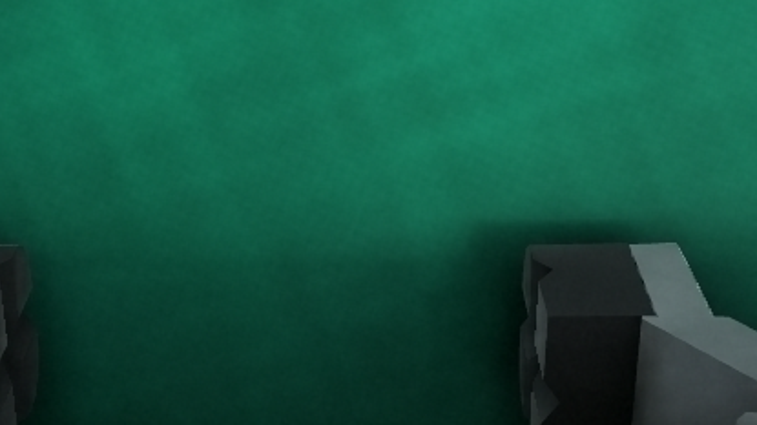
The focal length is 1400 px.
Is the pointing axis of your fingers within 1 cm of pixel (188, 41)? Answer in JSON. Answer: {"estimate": false}
